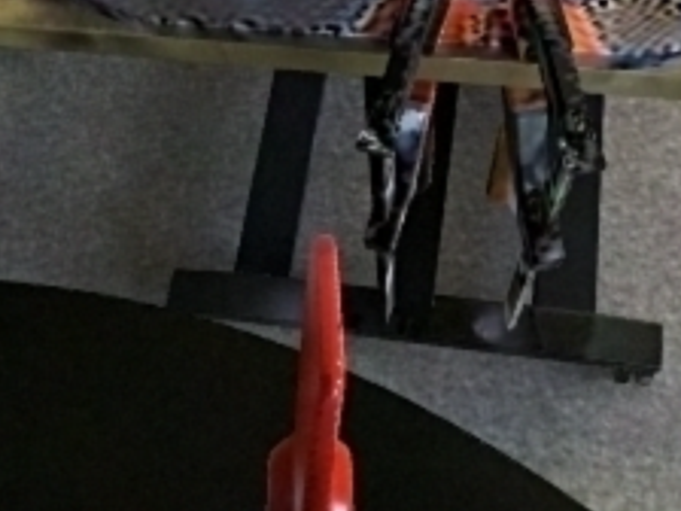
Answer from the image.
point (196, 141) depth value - 128 cm
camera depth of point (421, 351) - 112 cm
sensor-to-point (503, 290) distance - 114 cm
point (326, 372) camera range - 7 cm
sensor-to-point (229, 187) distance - 124 cm
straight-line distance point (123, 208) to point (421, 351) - 52 cm
